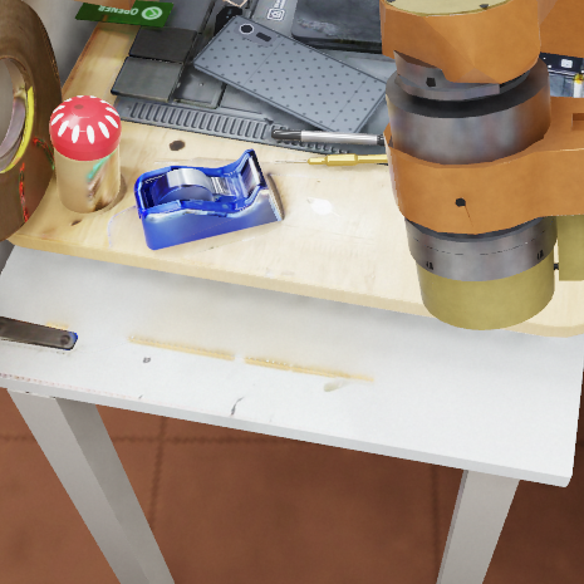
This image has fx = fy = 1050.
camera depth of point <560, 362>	32.1 inches
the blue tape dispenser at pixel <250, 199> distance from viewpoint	30.9 inches
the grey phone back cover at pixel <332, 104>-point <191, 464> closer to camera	the grey phone back cover at pixel <332, 104>
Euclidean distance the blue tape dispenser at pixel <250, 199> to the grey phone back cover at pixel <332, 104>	5.0 inches
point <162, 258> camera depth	31.4 inches
